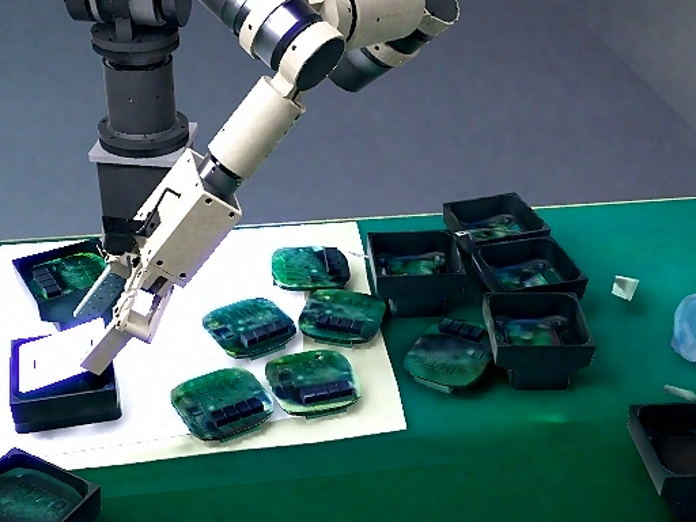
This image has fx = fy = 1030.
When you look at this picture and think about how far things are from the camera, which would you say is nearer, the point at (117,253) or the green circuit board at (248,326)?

The point at (117,253).

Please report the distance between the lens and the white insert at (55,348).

About 904 mm.

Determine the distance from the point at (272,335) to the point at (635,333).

My estimate is 368 mm.

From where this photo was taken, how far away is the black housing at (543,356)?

About 948 mm from the camera.

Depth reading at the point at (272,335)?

Its depth is about 1001 mm.

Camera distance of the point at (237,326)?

Maybe 1018 mm.

